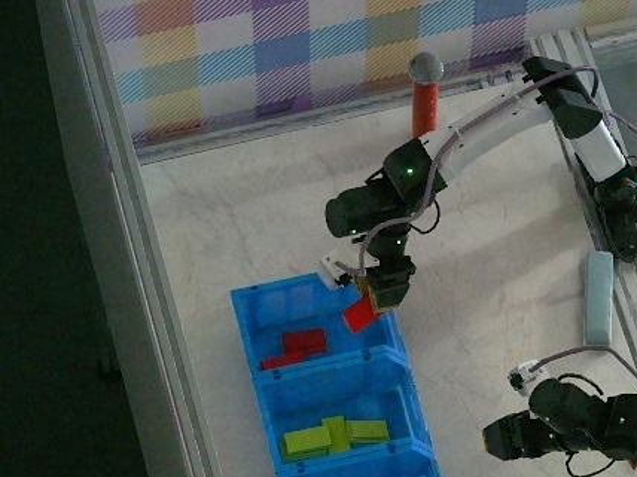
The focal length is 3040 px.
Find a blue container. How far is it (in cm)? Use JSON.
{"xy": [326, 390], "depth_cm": 444.8}
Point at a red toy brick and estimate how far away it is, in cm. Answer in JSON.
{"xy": [354, 320], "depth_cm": 440.3}
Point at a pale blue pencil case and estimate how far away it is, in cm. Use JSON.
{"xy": [594, 277], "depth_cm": 458.5}
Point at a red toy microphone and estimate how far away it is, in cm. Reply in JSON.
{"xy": [424, 106], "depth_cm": 459.8}
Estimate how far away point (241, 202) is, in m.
4.653
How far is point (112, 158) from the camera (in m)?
3.605
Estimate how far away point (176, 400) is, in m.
3.457
